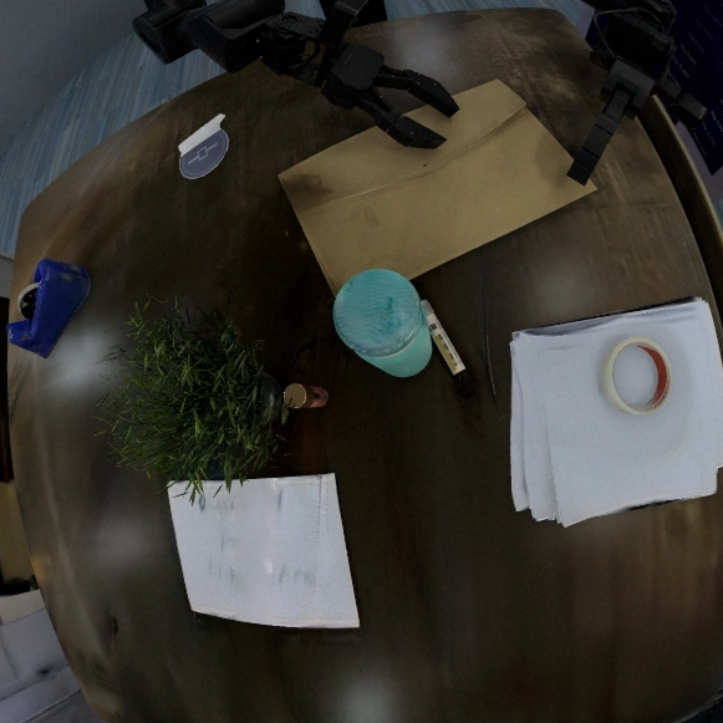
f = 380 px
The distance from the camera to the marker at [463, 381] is 428 mm.
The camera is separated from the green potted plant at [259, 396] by 391 mm.
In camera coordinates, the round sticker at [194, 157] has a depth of 577 mm.
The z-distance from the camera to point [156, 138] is 617 mm.
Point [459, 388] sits 442 mm from the camera.
